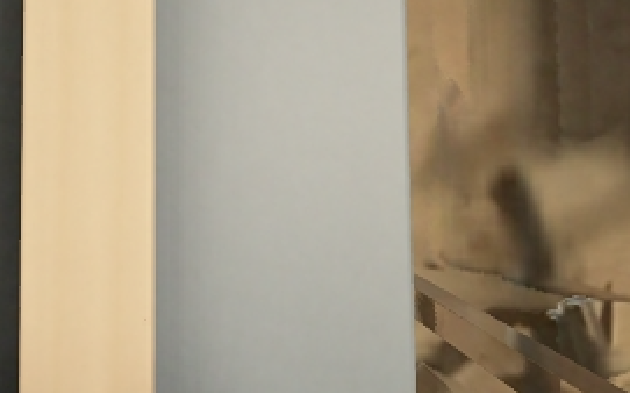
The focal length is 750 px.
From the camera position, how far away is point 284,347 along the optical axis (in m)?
0.102

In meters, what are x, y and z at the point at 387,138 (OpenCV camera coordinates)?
(0.009, -0.008, 0.106)

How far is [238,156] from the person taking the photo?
0.101 m

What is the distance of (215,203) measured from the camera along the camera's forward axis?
0.100m

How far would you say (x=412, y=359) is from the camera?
0.348 ft

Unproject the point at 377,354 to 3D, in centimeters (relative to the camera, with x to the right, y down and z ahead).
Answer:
(0.8, 2.1, 10.5)

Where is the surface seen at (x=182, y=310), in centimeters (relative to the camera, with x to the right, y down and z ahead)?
(-1.8, 1.5, 9.9)

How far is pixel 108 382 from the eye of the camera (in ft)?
0.222

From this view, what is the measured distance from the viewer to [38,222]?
0.067 metres

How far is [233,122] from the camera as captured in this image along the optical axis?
101 millimetres

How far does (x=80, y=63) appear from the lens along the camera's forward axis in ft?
0.223

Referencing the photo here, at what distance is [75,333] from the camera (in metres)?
0.067

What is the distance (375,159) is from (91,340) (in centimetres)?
5.1
